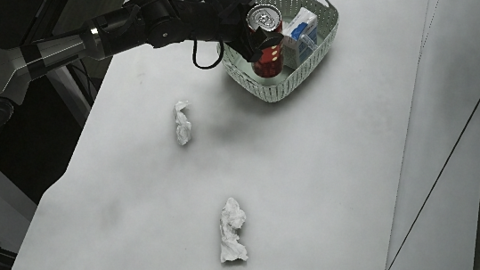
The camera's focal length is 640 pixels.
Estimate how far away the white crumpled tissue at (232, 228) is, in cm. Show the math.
Real size ≈ 10.1 cm
Opposite edges: (230, 197), (234, 259)
Size in the image = sqrt((234 - 230)^2 + (259 - 197)^2) = 62 px
Distance from the camera = focal length * real size / size in the image = 640 * 10.1 / 62 = 104.3 cm
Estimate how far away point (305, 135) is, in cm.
114.0
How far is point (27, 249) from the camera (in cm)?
110.8
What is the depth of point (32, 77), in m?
0.83
